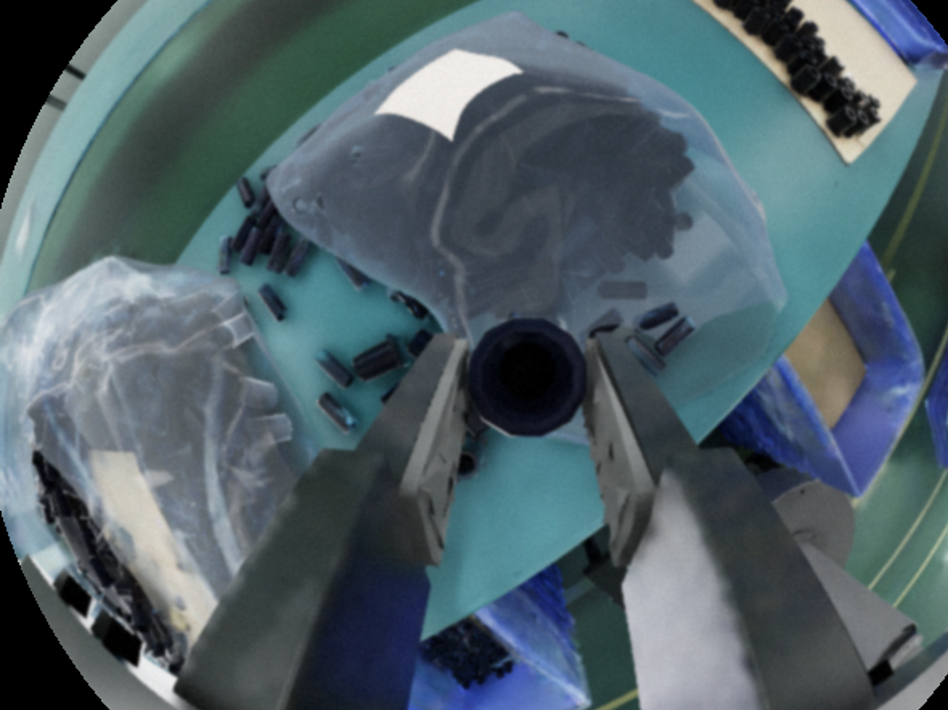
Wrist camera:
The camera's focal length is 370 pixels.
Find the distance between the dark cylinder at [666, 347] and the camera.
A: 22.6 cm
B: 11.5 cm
A

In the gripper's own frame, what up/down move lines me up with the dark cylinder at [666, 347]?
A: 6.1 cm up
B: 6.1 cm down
B

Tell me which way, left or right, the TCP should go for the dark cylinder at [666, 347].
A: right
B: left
A

